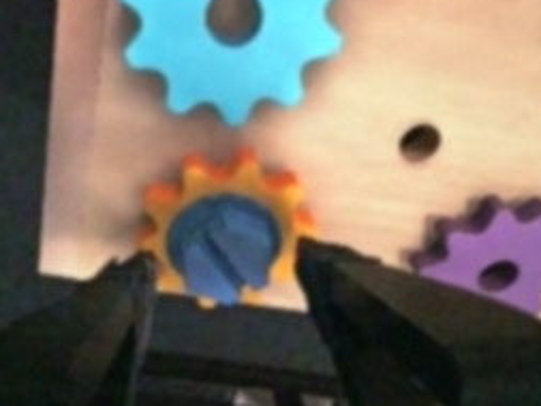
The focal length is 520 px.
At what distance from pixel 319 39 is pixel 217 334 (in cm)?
27.5

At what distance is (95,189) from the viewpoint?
146 millimetres

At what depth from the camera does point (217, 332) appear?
360 millimetres

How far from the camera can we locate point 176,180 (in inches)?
5.87

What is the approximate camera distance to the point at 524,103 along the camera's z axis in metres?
0.154

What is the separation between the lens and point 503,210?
0.162 metres

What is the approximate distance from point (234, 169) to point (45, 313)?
65mm

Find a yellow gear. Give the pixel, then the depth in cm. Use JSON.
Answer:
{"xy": [257, 186], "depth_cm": 14.4}

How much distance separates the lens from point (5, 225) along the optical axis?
290 mm

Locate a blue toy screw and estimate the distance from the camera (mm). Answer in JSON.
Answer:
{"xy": [219, 268], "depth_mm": 142}

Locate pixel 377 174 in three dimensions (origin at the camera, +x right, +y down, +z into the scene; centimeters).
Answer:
(3.1, -0.8, 15.9)

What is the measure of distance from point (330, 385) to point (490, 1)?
32.5 centimetres

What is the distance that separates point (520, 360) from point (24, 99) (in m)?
0.253

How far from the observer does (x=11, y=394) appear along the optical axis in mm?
66

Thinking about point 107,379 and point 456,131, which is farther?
point 456,131

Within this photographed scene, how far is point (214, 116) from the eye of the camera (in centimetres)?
14.1

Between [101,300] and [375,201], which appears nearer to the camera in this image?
[101,300]

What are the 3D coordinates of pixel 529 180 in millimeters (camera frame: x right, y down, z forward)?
(78, -6, 169)
